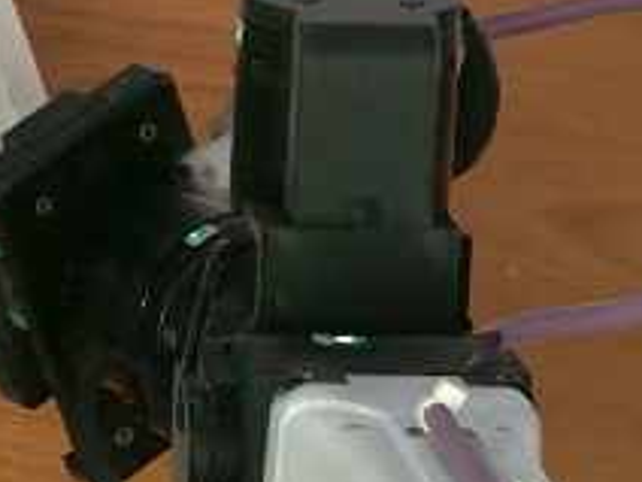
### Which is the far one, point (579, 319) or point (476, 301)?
point (476, 301)

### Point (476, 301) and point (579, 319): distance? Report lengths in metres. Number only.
0.31

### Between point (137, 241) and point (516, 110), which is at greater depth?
point (516, 110)

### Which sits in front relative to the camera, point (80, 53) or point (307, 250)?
point (307, 250)

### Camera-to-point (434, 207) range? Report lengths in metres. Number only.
1.37

